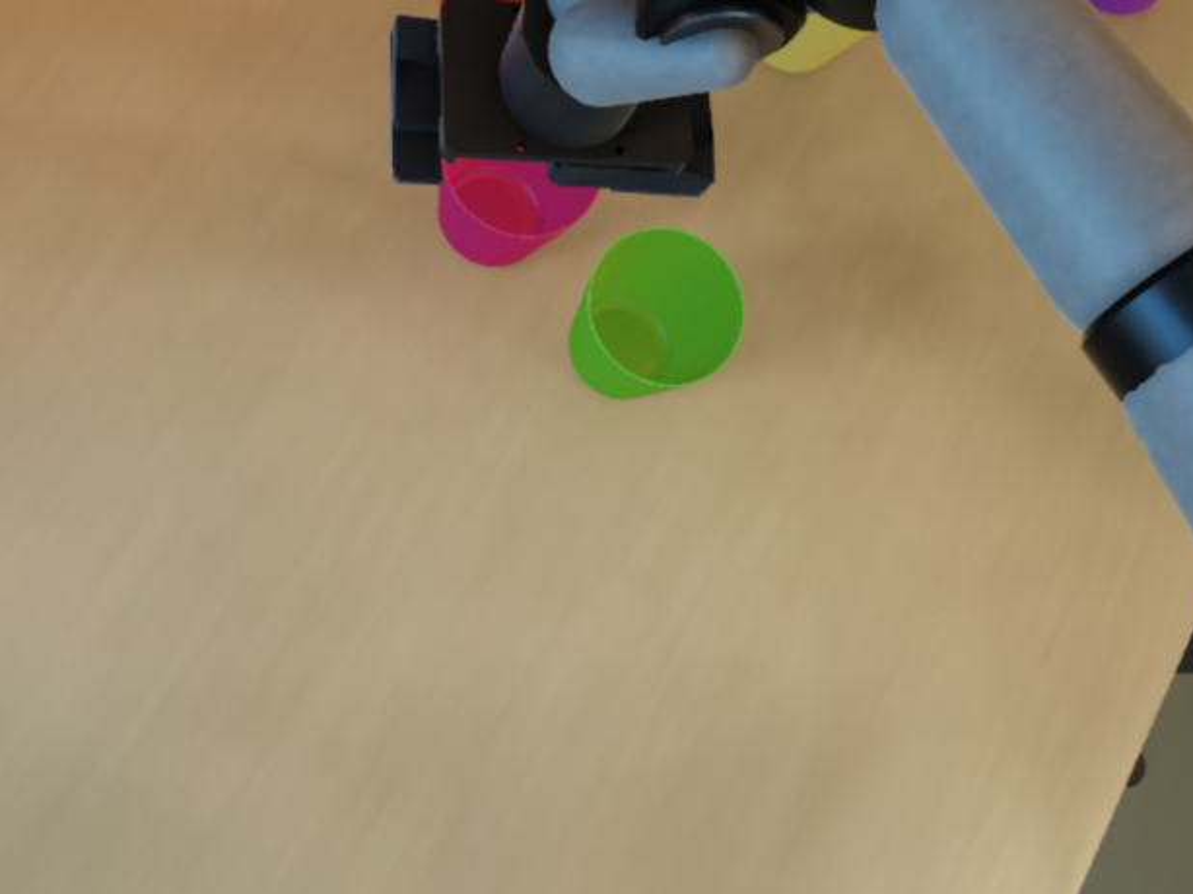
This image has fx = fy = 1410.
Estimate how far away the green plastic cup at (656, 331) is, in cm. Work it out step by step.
Physical size: about 8.6 cm
Edge pixels: (631, 398), (693, 233)
Apparent size = sqrt((693 - 631)^2 + (398 - 233)^2) = 176 px
Distance from the camera = focal length * physical size / apparent size = 1410 * 8.6 / 176 = 68.9 cm
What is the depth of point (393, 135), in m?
0.579
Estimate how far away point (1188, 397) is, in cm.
38.1
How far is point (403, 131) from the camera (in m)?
0.580
